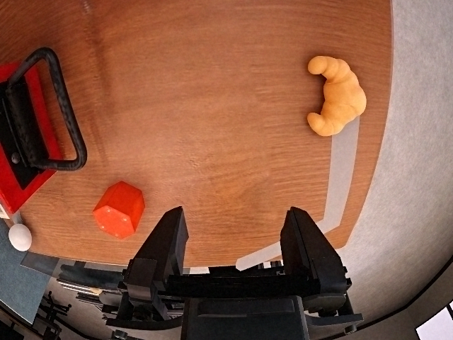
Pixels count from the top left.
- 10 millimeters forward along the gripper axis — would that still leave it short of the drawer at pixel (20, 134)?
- yes
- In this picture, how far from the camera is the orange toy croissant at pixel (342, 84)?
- The depth is 134 millimeters.
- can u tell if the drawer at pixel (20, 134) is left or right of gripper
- That's left.
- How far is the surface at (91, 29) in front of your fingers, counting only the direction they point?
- 79 millimeters more.
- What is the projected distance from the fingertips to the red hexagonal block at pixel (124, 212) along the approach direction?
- 37 millimeters in the pointing direction.
